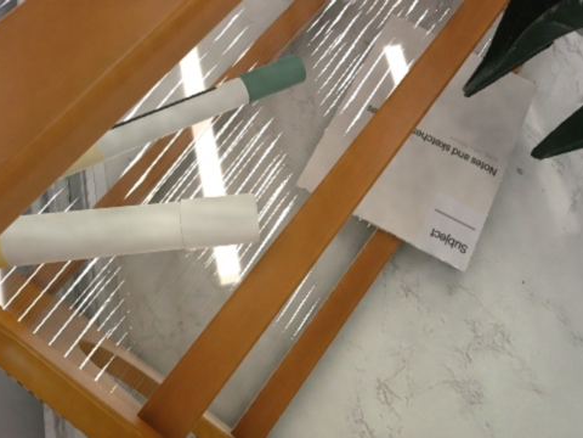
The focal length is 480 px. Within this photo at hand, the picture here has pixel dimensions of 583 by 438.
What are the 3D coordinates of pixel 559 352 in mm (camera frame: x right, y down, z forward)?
(214, 106, 372)

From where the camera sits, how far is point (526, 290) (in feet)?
1.260

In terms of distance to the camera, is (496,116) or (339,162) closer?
(339,162)

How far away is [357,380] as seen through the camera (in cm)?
35.0

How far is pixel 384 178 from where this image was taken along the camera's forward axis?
0.365 metres

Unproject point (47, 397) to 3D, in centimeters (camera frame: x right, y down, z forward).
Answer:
(-8.2, 6.0, 16.7)

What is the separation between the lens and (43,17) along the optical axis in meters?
0.075

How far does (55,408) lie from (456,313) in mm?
294

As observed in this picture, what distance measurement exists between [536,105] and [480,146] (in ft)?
0.348

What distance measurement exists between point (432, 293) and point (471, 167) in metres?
0.105

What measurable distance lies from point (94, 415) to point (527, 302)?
0.336m

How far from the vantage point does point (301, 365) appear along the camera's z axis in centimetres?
32.2

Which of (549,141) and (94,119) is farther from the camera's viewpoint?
(549,141)

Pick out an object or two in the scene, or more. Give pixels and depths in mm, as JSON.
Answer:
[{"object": "green capped marker", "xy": [232, 99], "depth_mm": 218}, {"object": "white cylinder", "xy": [130, 228], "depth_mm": 188}]

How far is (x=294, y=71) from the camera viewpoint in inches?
8.80

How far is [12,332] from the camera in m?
0.173

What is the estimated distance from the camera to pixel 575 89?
0.447 m
